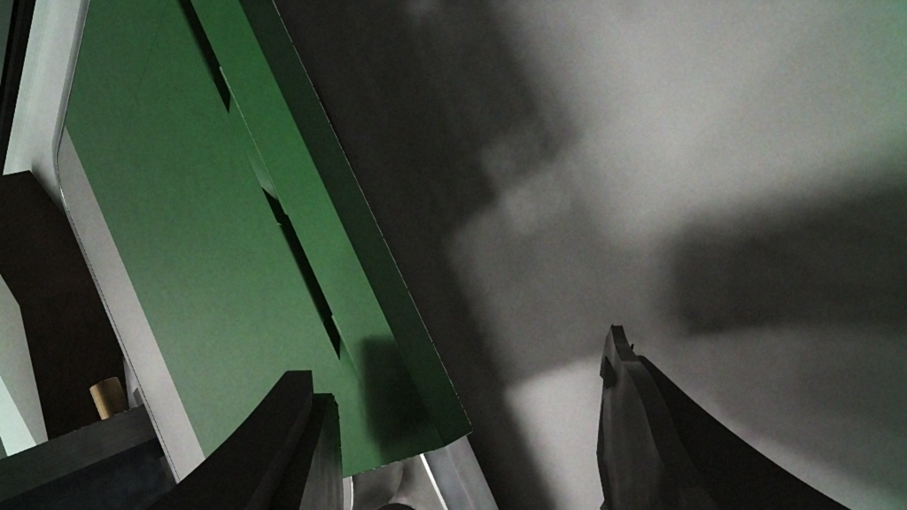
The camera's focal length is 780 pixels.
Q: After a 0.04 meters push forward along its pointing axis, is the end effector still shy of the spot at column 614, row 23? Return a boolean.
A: False
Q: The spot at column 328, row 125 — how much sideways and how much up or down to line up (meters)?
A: Left 0.022 meters / up 0.044 meters
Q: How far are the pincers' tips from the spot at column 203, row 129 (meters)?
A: Approximately 0.075 meters
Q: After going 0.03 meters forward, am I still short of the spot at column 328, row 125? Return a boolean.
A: False
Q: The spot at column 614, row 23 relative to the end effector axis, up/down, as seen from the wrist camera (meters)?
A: Up 0.059 meters
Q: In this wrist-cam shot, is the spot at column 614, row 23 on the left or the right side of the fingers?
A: Right
